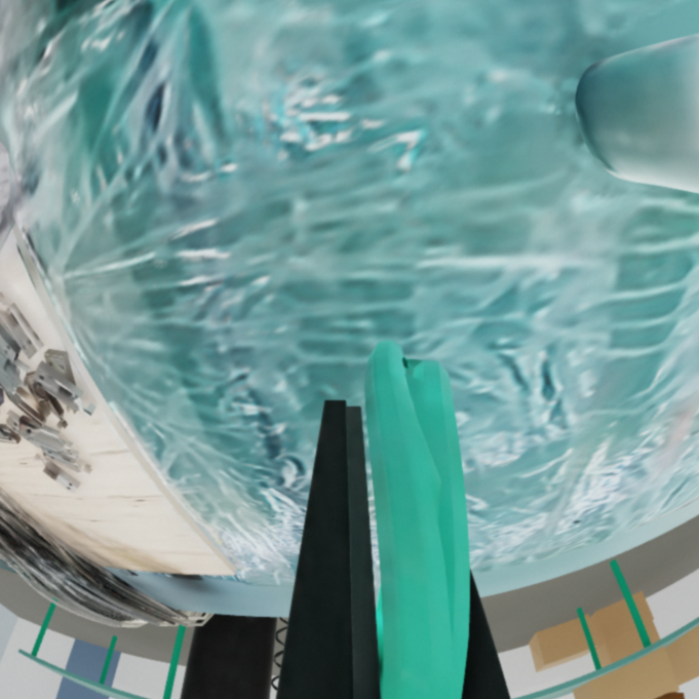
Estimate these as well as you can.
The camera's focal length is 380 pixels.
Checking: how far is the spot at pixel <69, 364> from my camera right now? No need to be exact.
14 cm.
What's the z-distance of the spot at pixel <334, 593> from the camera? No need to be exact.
4 cm.
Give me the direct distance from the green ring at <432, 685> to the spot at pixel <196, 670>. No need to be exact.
72 cm.
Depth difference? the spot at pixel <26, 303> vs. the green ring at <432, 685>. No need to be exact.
11 cm.
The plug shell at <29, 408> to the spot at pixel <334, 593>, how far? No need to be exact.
20 cm.
